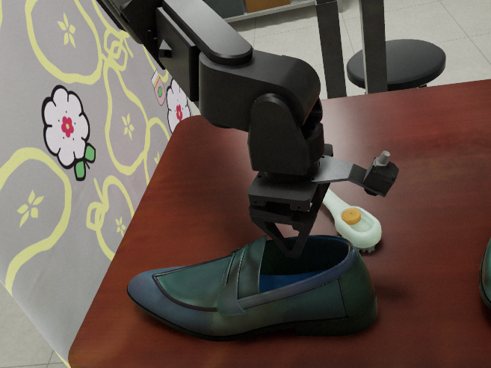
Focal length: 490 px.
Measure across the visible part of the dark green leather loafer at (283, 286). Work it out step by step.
True span ≈ 30.1 cm
Endpoints: (127, 294), (372, 282)
Span in the image = √((372 - 127)² + (294 - 282)²) = 245 px
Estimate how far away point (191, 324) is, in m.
0.580
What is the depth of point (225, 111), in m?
0.461
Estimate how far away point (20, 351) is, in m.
1.621
